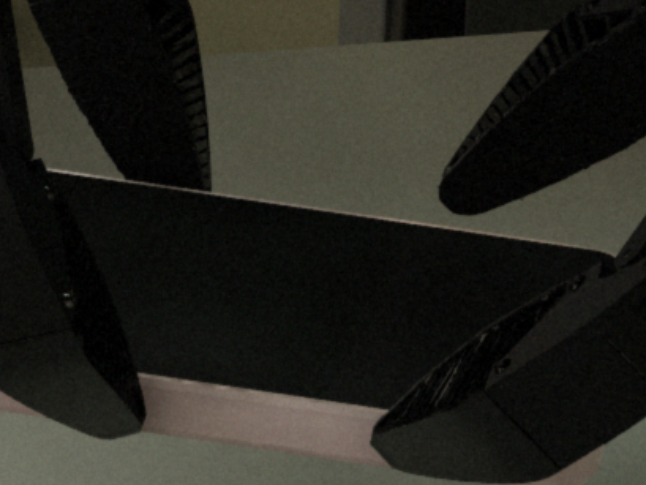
<question>What's the range from the camera to the point at (548, 275)? Report lengths in centimetres. Number only.</question>
<answer>148</answer>
<question>What's the range from the camera to the point at (79, 247)? Report lengths in centimetres. Number only.</question>
<answer>141</answer>
<question>What's the range from the camera to the point at (264, 266)? Report lengths in centimetres. Number only.</question>
<answer>148</answer>
<question>What's the range from the camera to the point at (60, 409)? Report lengths in centimetres. Number only.</question>
<answer>143</answer>
<question>What's the range from the camera to the point at (327, 424)? Report lengths in centimetres. Number only.</question>
<answer>144</answer>
<question>What's the range from the camera to the point at (98, 33)? Report lengths in centimetres. Number only.</question>
<answer>149</answer>
<question>distance the point at (79, 247) and the point at (264, 266)
Report lengths in centimetres. Number only.</question>
<answer>8</answer>
